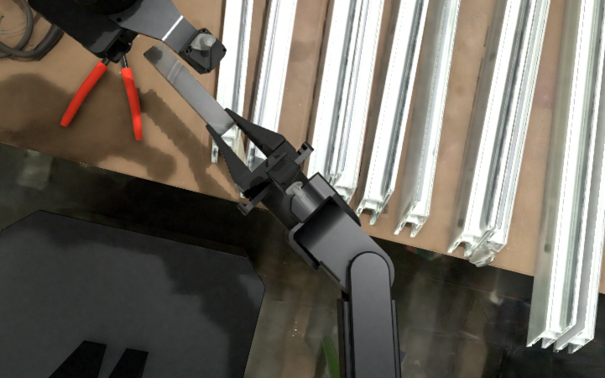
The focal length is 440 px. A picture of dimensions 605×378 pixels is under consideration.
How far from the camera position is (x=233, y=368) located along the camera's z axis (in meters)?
1.06

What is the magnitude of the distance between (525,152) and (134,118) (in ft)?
1.91

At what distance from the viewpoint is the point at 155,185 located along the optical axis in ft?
4.21

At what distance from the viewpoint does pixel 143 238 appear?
40.47 inches

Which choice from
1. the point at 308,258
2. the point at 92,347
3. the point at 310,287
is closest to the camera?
the point at 308,258

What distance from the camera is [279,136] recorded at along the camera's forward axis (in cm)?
46.4

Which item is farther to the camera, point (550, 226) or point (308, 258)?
point (550, 226)

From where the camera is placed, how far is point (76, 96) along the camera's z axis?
55.3 centimetres

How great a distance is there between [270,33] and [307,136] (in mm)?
147

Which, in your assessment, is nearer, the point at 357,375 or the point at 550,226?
the point at 357,375

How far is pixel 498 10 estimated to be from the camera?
2.193 ft

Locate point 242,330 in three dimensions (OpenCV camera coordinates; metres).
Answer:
(-0.146, 0.343, 1.065)

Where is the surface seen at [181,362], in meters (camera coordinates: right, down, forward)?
(-0.285, 0.408, 1.037)

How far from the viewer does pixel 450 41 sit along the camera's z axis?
62.9 centimetres

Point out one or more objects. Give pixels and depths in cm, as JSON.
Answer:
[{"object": "white profile", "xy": [546, 291], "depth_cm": 65.5}, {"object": "grey metal strip", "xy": [217, 121], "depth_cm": 48.2}]

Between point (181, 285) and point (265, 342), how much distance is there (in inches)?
16.28

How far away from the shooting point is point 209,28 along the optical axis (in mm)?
598

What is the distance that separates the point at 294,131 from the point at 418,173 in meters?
0.18
